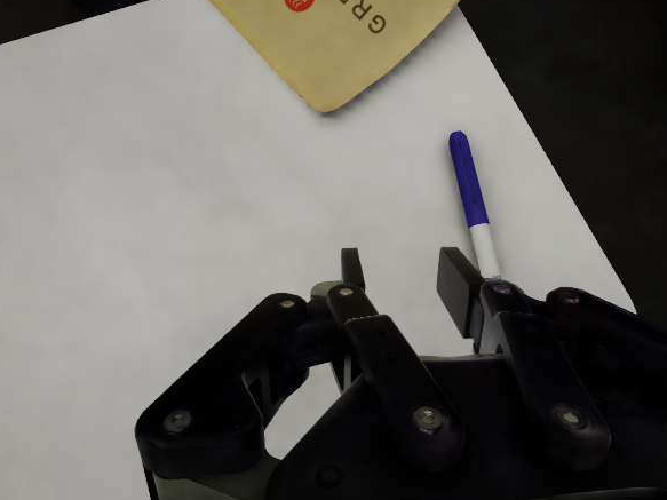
Q1. So how far away from us is the marker located at (x=492, y=267) in this picture? Round it. Say it as you would aloud.
A1. Twenty-three centimetres

Q2. For this image, is point (x=357, y=18) less than 20 centimetres away from the camera? (yes/no)
A2. No

Q3. What is the distance between the camera and point (x=277, y=142)? Round it. Say it as you would aloud.
A3. Twenty-six centimetres

Q4. What distance separates point (x=392, y=258) from the camera? Round it. Say it as you would aloud.
A4. Twenty-four centimetres

Q5. For point (x=566, y=44) and point (x=296, y=17), which is farther from the camera?
A5. Point (x=566, y=44)

Q6. Figure out whether point (x=426, y=427) or point (x=331, y=275) is nearer the camera.
A6. Point (x=426, y=427)

Q7. What's the distance between the marker located at (x=492, y=267) and point (x=357, y=18)? Round it. Say it as you would aloud.
A7. Nineteen centimetres

